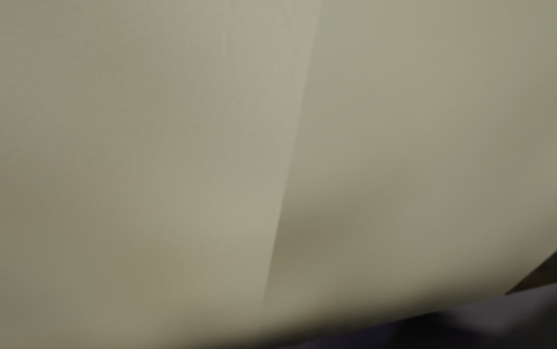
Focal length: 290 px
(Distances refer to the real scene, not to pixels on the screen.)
[INFO] distance from the spot at <382, 211> to the spot at <516, 8>: 12.2 inches
[INFO] the spot at <374, 283> compared to the spot at <14, 304>, nearer: The spot at <14, 304>
[INFO] nearest to cam (the spot at <382, 211>|the spot at <125, 85>): The spot at <125, 85>
[INFO] farther from lens, the spot at <225, 56> or the spot at <516, 8>: The spot at <516, 8>
[INFO] camera depth of the spot at <229, 234>: 16.9 inches
[INFO] true distance the spot at <125, 85> to the spot at <14, 304>: 14.7 inches
